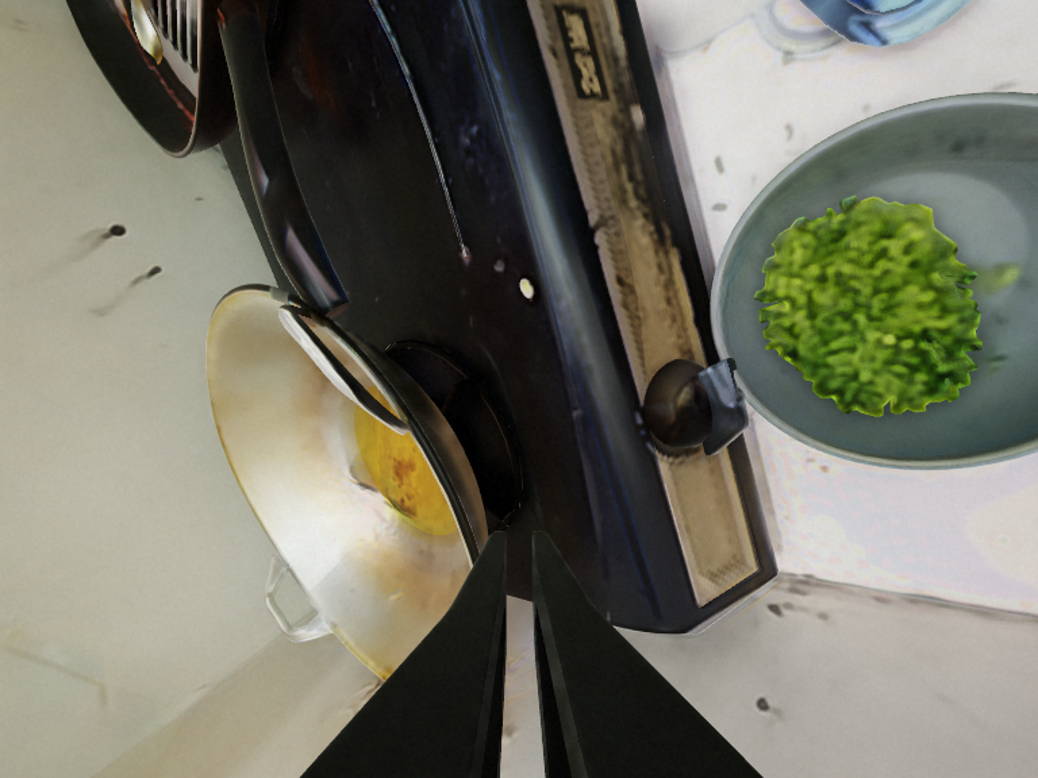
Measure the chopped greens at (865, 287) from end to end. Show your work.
True size ≈ 11.6 cm
Edge pixels: (860, 202), (875, 417)
Size in pixels = √((875 - 860)² + (417 - 202)²) = 216 px
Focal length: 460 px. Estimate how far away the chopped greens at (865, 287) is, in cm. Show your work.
Depth = focal length × true size / size in pixels = 460 × 11.6 / 216 = 24.7 cm
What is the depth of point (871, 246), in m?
0.25
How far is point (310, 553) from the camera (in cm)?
41.7
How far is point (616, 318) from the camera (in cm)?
26.4
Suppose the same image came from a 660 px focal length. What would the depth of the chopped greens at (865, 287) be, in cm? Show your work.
Depth = focal length × true size / size in pixels = 660 × 11.6 / 216 = 35.4 cm
